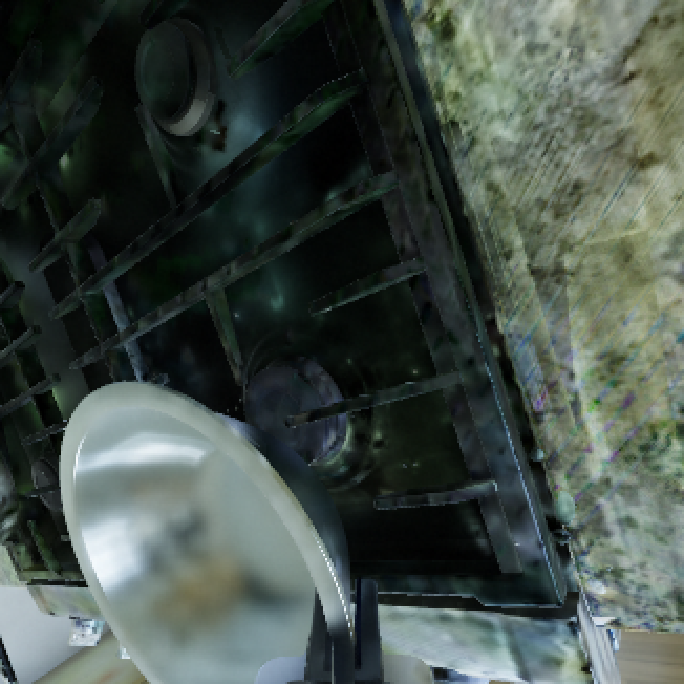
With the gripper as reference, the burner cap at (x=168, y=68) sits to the left.
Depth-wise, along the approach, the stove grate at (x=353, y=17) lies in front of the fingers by 12.9 cm.
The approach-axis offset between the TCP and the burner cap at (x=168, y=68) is 22.5 cm.
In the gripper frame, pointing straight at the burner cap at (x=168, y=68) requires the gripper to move up.
